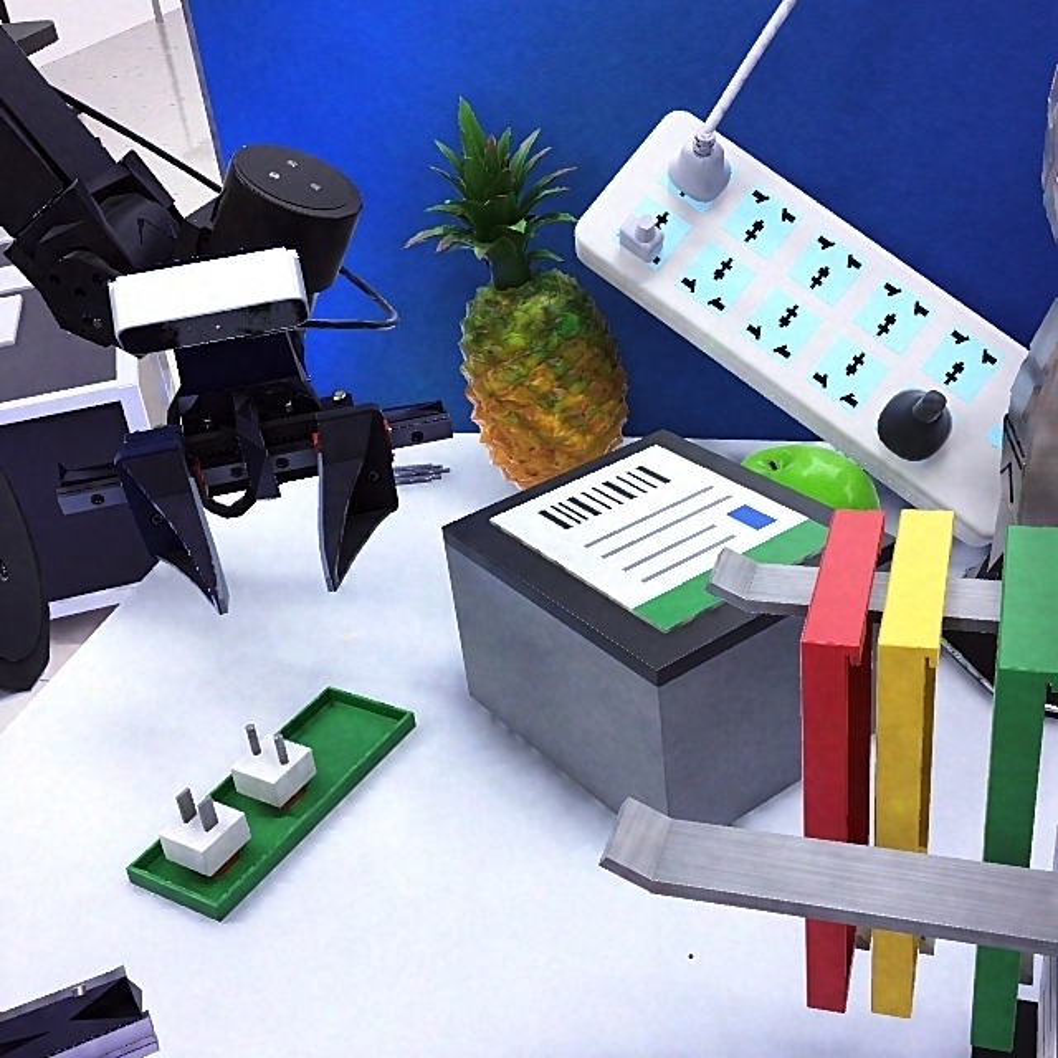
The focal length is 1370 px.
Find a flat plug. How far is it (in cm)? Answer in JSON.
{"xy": [200, 848], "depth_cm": 55.2}
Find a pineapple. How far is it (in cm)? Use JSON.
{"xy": [513, 328], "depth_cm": 75.9}
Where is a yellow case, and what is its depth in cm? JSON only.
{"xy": [906, 622], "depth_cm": 32.7}
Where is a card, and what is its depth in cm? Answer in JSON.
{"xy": [625, 529], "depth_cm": 58.5}
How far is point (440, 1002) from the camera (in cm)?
50.2
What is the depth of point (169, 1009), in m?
0.514
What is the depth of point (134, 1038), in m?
0.261
